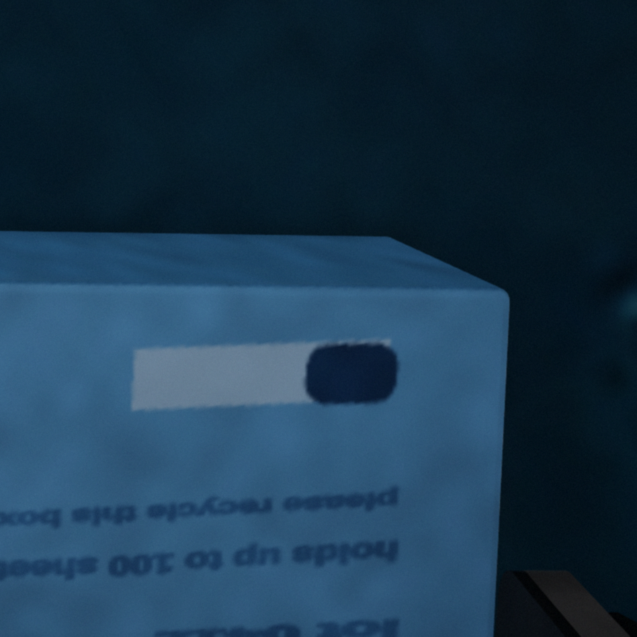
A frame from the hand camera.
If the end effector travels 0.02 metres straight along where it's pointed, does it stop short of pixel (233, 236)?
yes

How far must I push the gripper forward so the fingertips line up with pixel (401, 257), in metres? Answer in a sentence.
The remaining forward travel before the fingers are even with pixel (401, 257) is 0.008 metres.

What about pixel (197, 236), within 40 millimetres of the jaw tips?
no

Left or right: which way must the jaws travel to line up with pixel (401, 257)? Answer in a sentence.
Horizontally, pixel (401, 257) is offset from the gripper to the right.

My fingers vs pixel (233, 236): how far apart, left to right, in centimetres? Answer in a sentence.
The left/right gap between the gripper fingers and pixel (233, 236) measures 1.4 centimetres to the right.

